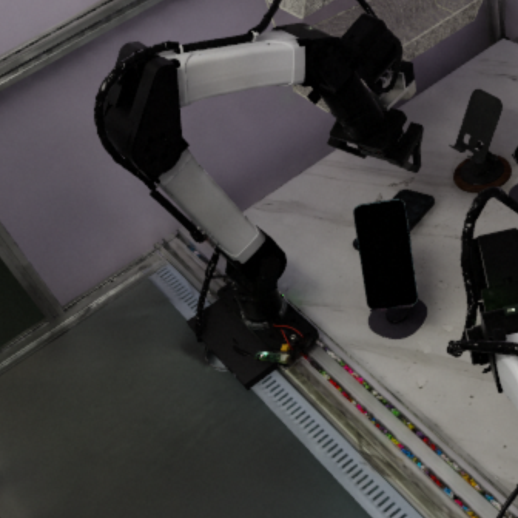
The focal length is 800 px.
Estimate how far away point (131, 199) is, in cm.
134.4
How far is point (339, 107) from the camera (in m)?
1.076
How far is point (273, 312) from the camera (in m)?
1.189
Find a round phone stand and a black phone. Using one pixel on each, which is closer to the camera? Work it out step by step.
Round phone stand: pixel (478, 176), depth ≈ 131.5 cm
Black phone: pixel (387, 284), depth ≈ 110.7 cm
Compare the depths: 110.7 < 131.5
Closer to the camera: black phone
